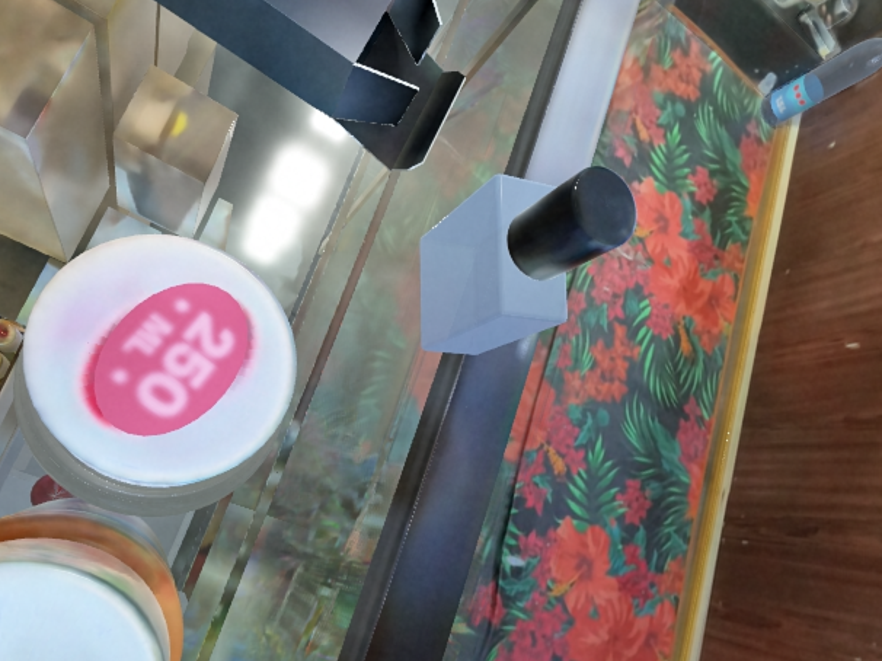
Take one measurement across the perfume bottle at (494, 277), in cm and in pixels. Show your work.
Real size ≈ 6.4 cm
Edges: (494, 176), (494, 347)
Size in pixels = 347 − 176 = 171 px
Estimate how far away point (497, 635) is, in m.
1.327
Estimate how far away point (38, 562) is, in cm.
9.1
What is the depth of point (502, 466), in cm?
137.5
